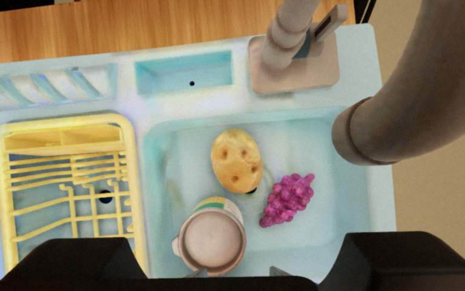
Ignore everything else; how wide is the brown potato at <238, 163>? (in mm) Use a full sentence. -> Measured across, the brown potato at <238, 163> comes to 53 mm.
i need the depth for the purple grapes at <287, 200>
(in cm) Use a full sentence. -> The distance between the lens and the purple grapes at <287, 200> is 22.9 cm.
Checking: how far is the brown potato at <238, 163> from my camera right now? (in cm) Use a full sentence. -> Looking through the camera, the brown potato at <238, 163> is about 22.8 cm away.
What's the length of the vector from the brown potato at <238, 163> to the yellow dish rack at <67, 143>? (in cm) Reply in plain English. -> Straight-line distance, the brown potato at <238, 163> to the yellow dish rack at <67, 143>: 16.4 cm.
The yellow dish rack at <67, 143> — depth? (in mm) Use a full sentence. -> The yellow dish rack at <67, 143> is at a depth of 207 mm.
